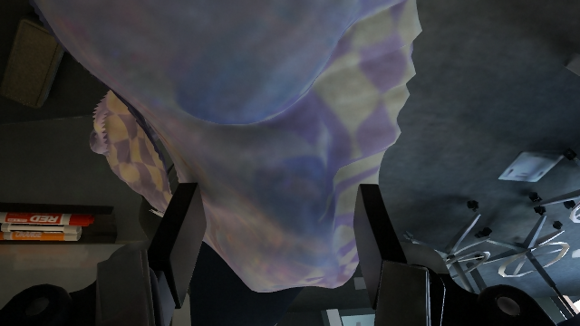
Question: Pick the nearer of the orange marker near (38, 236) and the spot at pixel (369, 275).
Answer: the spot at pixel (369, 275)

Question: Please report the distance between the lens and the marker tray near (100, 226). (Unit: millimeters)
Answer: around 534 millimeters

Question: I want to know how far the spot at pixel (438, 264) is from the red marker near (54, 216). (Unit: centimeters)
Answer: around 54.5 centimeters

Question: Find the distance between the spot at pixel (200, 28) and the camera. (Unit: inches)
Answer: around 2.4 inches

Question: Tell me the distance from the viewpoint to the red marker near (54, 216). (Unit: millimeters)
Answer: around 483 millimeters

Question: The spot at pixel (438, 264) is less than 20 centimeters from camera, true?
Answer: yes

